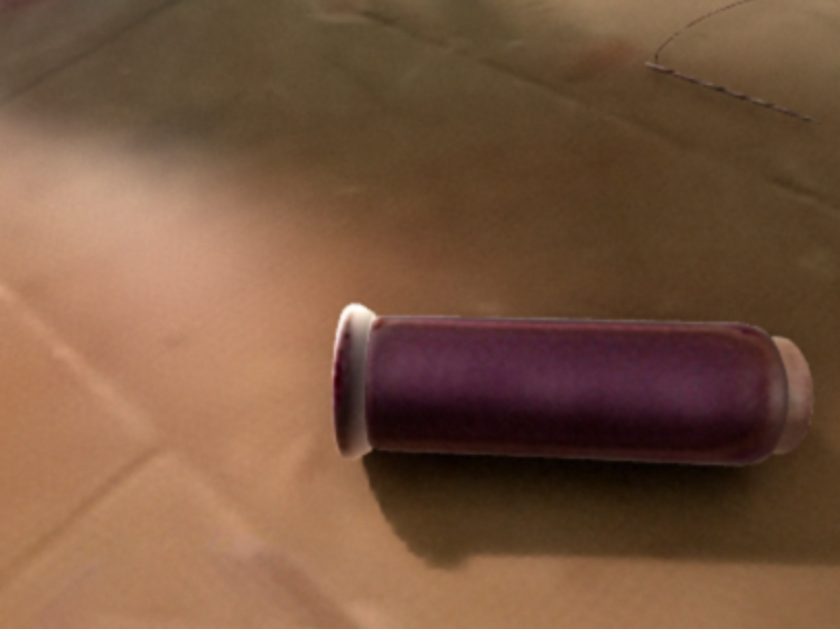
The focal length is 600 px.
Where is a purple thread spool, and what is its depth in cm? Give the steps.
Location: (739, 418)
Edge pixels: (332, 382), (812, 388)
Span in the image = sqrt((812 - 332)^2 + (388 - 382)^2) = 480 px
Physical span: about 6.1 cm
Distance = focal length * physical span / span in the image = 600 * 6.1 / 480 = 7.6 cm
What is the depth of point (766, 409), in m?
0.075
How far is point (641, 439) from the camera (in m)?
0.078
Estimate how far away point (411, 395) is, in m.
0.079
